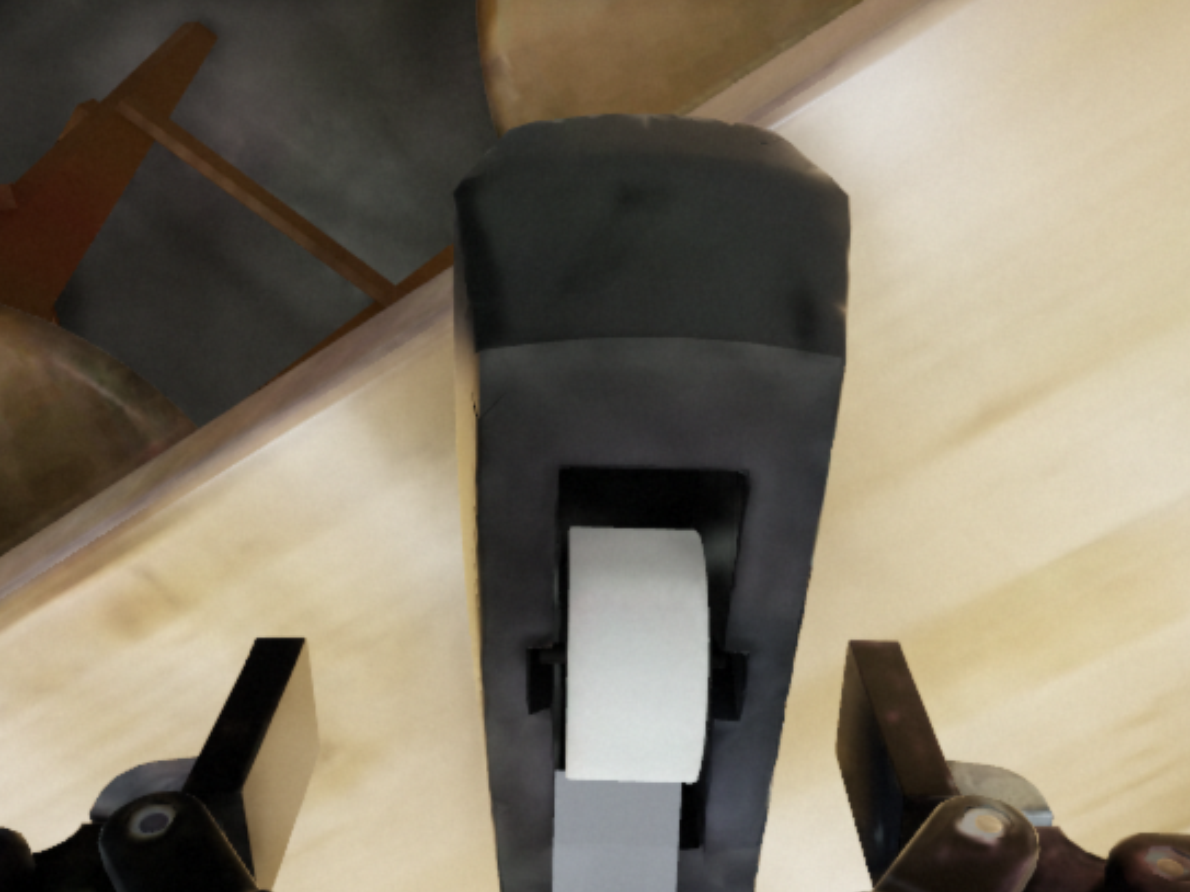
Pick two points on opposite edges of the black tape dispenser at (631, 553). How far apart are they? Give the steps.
Actual size ≈ 4.9 cm
Opposite edges: (462, 553), (814, 553)
Apparent size = 814 − 462 = 352 px
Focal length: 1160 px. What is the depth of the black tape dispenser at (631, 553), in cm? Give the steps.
Depth = focal length × actual size ÷ apparent size = 1160 × 4.9 ÷ 352 = 16.1 cm
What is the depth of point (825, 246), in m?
0.152
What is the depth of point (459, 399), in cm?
17.0
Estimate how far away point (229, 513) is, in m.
0.215
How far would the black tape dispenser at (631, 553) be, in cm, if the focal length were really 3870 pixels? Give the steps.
Depth = focal length × actual size ÷ apparent size = 3870 × 4.9 ÷ 352 = 53.9 cm
